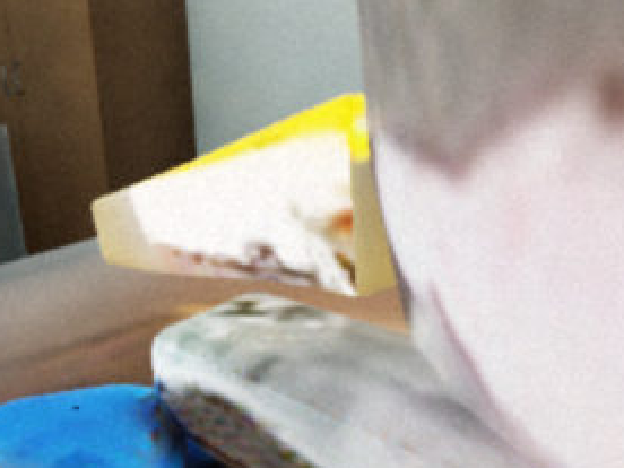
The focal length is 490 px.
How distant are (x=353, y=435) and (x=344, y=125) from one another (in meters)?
0.063

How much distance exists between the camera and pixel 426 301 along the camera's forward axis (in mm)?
72

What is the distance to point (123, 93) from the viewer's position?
72.44 inches

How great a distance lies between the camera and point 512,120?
4.4 centimetres

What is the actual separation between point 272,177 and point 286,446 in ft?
0.217

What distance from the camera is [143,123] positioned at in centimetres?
195.2

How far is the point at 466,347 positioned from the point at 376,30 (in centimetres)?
4.3

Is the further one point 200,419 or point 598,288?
point 200,419

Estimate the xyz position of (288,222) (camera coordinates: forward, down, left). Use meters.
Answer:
(0.129, -0.003, 0.007)

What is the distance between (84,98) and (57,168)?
342 mm

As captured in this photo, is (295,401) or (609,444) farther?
(295,401)

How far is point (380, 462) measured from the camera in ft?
0.211

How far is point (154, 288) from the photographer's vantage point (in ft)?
0.639

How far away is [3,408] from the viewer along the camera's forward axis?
0.088m

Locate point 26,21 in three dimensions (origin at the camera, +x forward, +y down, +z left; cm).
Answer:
(181.5, -83.9, 113.4)

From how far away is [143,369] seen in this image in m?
0.130

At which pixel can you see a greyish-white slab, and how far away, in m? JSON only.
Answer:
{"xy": [351, 430], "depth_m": 0.067}

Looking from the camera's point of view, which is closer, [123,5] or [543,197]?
[543,197]
